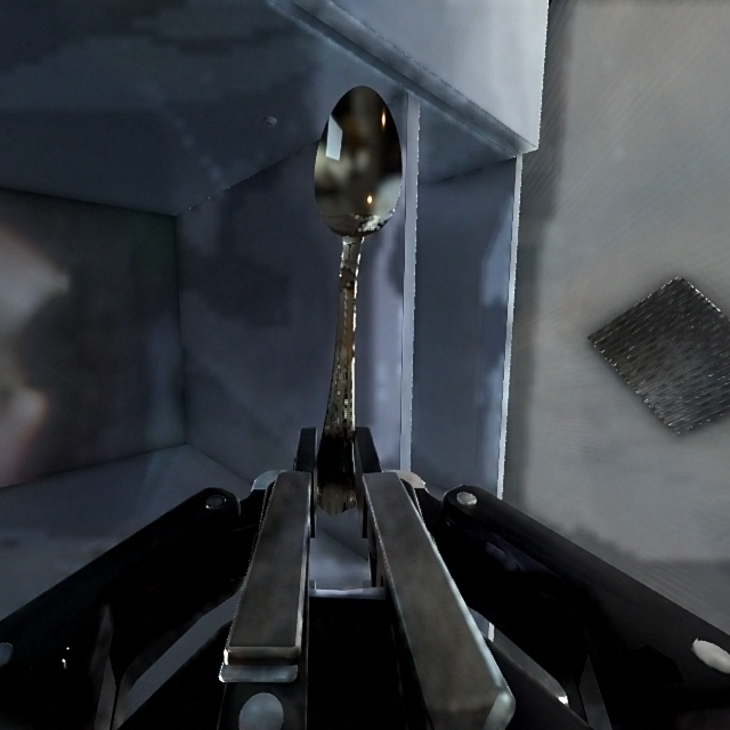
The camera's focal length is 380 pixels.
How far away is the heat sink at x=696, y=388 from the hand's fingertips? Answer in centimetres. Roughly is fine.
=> Roughly 25 centimetres.
